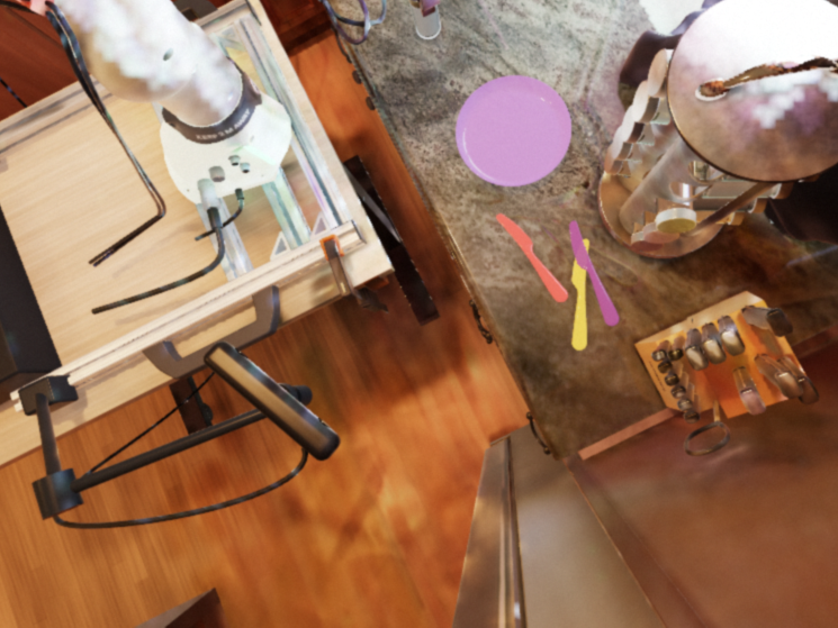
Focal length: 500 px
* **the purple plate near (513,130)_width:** 19 cm
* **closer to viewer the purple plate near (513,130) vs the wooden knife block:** the wooden knife block
